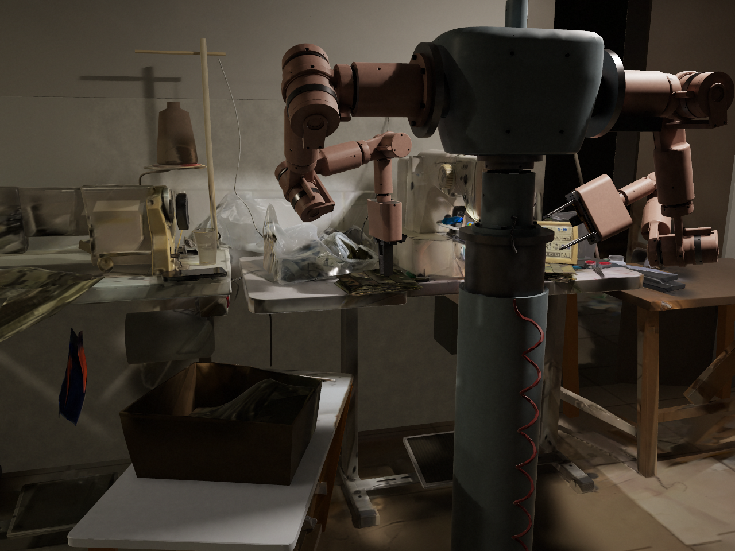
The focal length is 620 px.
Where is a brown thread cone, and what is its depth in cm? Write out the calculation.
Pixel: (174, 138)
Opposite edges: (177, 102), (177, 164)
Span in pixels = 164 - 102 = 62 px
True span: about 16.0 cm
Distance from the camera = focal length * true span / span in pixels = 620 * 16.0 / 62 = 160.0 cm
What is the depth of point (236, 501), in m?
1.115
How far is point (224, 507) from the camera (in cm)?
109.7
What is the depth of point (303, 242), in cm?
190.3
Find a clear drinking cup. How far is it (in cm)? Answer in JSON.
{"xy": [207, 242], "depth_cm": 172.8}
